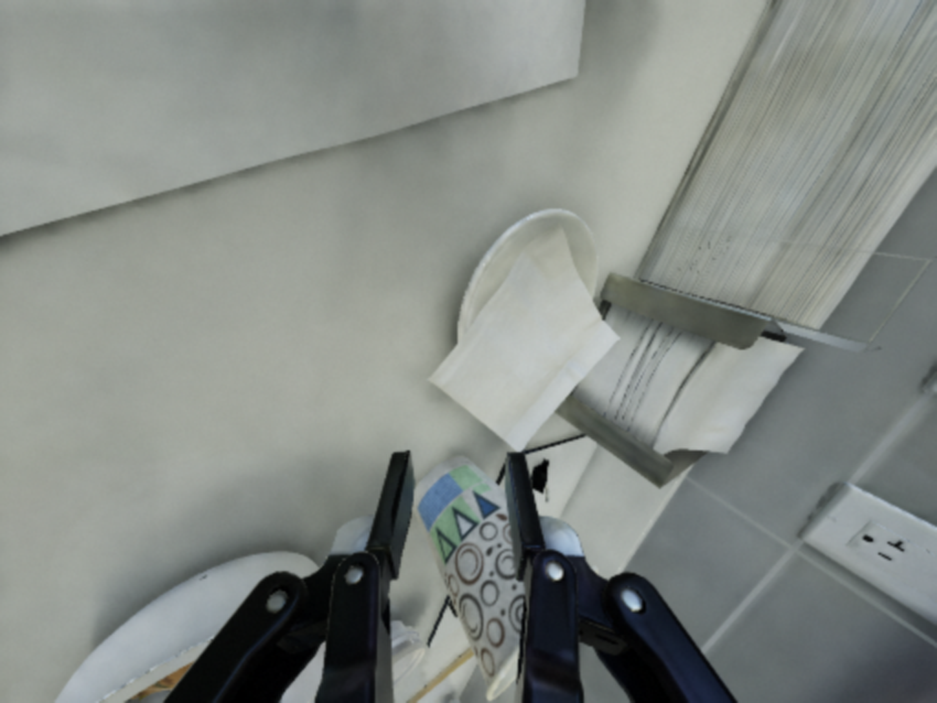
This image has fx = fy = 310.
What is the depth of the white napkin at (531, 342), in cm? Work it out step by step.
Actual span ≈ 12.0 cm
Edge pixels: (474, 416), (581, 280)
Apparent span = √((581 - 474)² + (416 - 280)²) = 173 px
Depth = focal length × actual span / apparent span = 310 × 12.0 / 173 = 21.5 cm
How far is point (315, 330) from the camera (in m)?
0.140
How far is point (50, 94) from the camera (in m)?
0.075
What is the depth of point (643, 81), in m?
0.193
